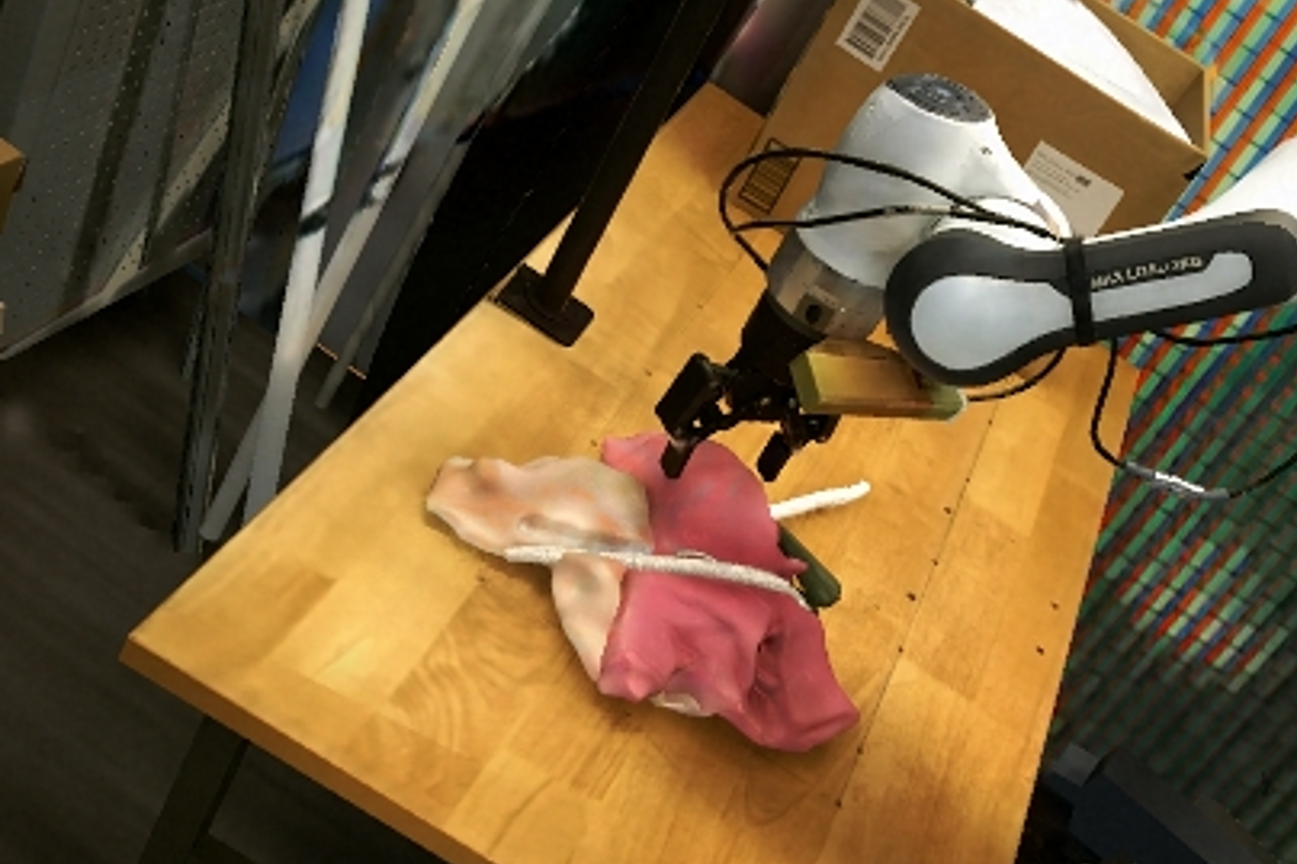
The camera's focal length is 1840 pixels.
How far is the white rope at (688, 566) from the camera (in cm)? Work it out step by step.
True size ≈ 13.0 cm
Edges: (625, 552), (799, 592)
Apparent size = √((799 − 625)² + (592 − 552)²) = 179 px
Distance = focal length × true size ÷ apparent size = 1840 × 13.0 ÷ 179 = 133.6 cm
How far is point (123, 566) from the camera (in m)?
2.367
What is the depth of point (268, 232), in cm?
275.6
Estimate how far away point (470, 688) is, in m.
1.235
